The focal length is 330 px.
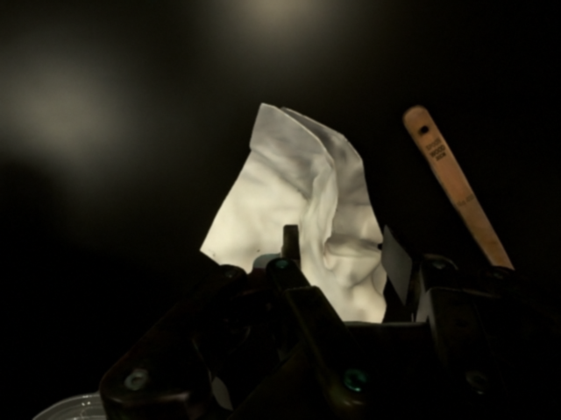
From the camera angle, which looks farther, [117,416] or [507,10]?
[507,10]

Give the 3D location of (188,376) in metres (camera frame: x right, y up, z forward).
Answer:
(-0.020, -0.037, 0.074)

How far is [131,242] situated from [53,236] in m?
0.064

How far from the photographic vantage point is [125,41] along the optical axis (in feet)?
0.844

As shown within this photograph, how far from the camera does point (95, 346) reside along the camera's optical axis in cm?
29.3

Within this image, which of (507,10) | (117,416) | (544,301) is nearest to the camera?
(117,416)

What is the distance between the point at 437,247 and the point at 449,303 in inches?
8.60

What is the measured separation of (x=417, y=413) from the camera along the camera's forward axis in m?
0.069

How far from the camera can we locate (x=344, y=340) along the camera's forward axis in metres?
0.080

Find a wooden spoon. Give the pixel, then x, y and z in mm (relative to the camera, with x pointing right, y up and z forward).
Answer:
[466, 207], at (157, 2, 280)

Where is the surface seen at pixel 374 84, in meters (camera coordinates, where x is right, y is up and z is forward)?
(0.076, 0.102, 0.270)

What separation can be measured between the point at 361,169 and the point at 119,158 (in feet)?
0.627

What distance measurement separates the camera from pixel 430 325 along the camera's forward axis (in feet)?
0.303

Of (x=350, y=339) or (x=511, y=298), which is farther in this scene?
(x=511, y=298)

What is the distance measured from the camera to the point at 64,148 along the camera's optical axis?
26.7 centimetres

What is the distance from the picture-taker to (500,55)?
0.887ft

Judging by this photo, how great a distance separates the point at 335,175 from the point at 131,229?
0.178 metres

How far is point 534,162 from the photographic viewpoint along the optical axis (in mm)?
285
